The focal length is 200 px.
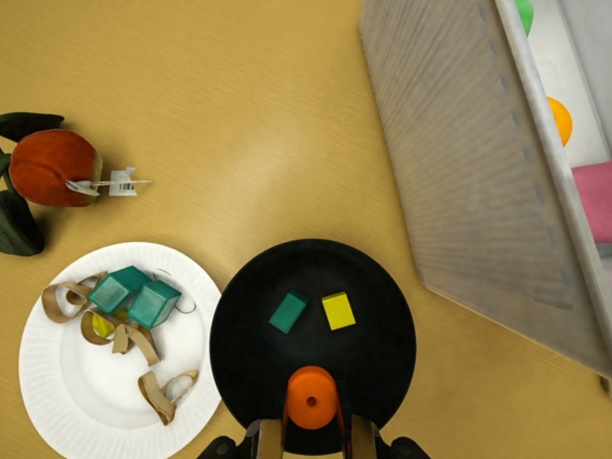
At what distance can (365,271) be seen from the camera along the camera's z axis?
0.200m

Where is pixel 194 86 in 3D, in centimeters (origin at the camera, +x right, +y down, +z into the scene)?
(-14.3, -18.4, 25.6)

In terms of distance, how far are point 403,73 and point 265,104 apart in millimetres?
159

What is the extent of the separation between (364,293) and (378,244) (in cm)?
6.0

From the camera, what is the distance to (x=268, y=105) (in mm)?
253

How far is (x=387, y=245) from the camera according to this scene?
0.787 ft

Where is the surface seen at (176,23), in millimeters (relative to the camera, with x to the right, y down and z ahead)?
(-171, -274, 262)

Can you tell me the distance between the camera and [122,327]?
0.213 meters

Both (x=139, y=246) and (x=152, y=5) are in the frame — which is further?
(x=152, y=5)

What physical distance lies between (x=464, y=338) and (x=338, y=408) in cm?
19.3

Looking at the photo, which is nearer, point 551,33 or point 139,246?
point 139,246

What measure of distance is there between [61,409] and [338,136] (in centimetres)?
42.4

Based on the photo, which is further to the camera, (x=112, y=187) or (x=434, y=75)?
(x=112, y=187)

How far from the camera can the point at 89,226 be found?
24.6 centimetres

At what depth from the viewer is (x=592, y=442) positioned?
0.224 m

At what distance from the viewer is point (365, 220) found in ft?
0.795

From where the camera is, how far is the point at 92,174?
0.213 meters
